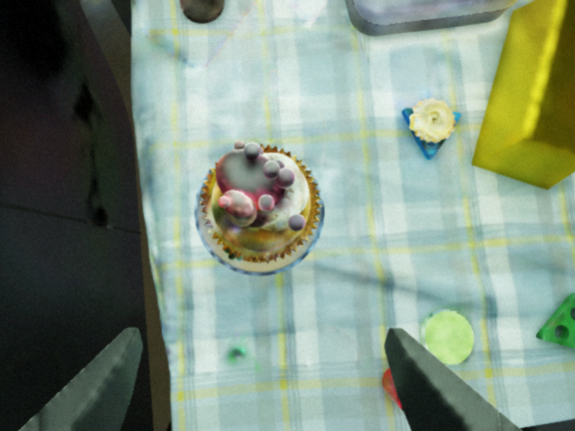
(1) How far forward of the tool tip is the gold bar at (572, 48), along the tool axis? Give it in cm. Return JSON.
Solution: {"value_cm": 21.7}
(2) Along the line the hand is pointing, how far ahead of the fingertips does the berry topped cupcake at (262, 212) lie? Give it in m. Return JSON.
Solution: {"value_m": 0.061}
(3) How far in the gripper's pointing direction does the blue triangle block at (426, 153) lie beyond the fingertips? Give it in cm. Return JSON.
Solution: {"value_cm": 20.6}
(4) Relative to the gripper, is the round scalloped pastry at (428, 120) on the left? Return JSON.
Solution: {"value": false}
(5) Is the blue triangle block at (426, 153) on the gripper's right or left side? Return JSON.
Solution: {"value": "right"}
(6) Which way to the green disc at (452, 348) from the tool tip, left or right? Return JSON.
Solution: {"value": "right"}
